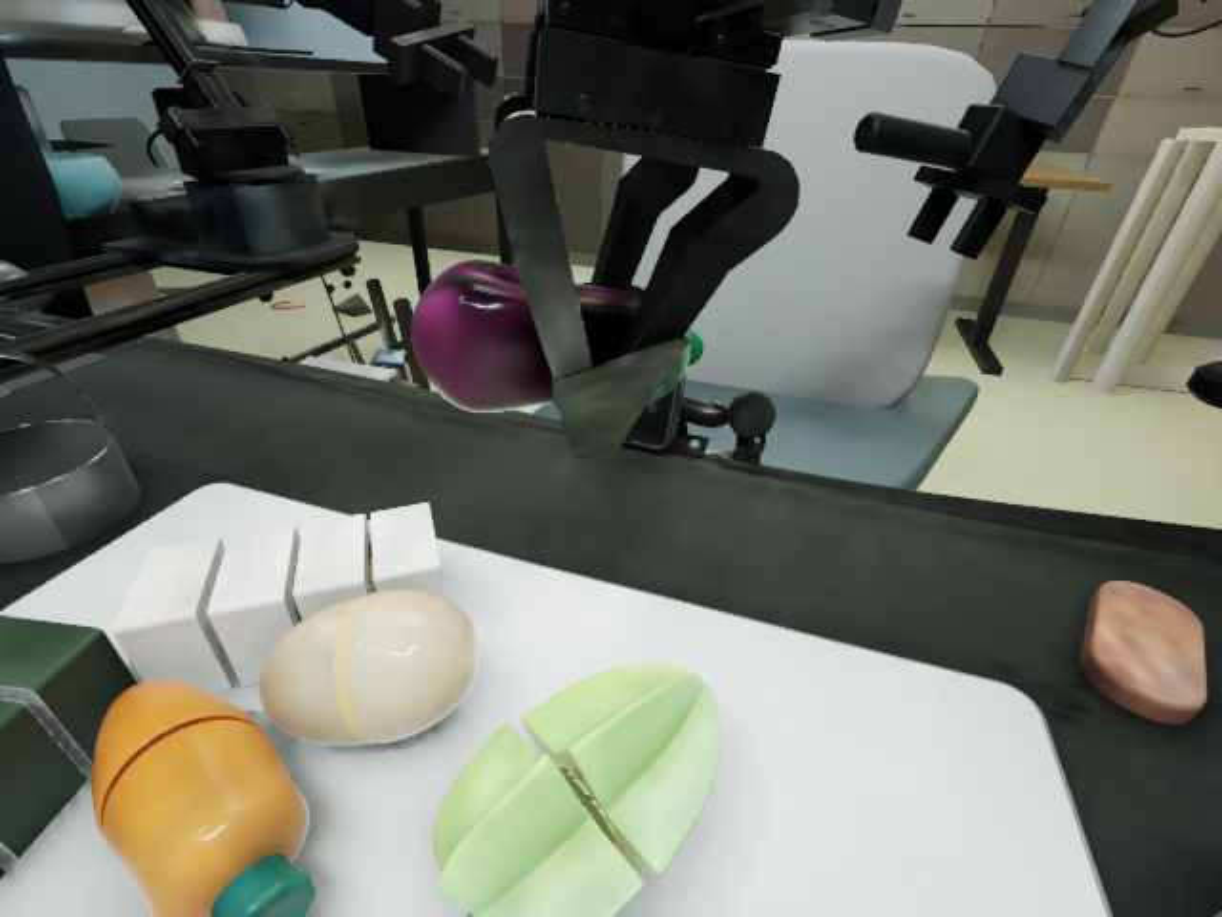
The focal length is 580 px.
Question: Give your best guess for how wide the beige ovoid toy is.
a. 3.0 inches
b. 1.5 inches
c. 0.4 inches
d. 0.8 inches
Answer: b

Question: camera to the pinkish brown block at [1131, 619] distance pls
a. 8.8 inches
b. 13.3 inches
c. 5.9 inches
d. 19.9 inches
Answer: a

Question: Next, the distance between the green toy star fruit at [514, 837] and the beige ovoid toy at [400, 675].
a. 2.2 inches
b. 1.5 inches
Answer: a

